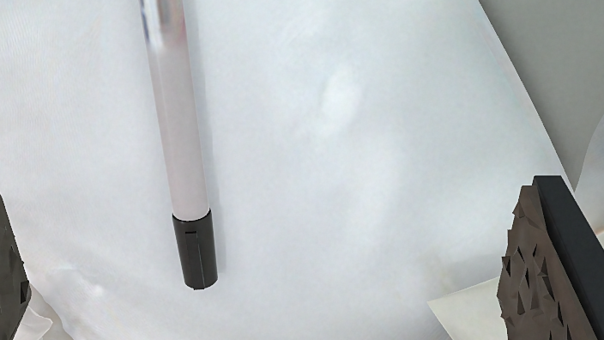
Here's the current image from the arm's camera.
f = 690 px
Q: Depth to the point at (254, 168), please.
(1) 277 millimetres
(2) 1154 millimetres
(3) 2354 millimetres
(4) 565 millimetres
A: (1)
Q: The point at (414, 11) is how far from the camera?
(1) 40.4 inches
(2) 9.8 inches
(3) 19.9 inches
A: (2)
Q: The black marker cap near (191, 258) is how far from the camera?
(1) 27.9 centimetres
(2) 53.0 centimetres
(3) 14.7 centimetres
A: (1)
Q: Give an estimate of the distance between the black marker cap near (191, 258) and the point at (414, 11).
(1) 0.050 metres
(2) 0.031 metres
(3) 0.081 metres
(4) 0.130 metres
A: (4)
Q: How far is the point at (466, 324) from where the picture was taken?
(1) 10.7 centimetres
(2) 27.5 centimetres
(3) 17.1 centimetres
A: (2)
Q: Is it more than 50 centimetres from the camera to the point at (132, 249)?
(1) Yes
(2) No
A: (2)
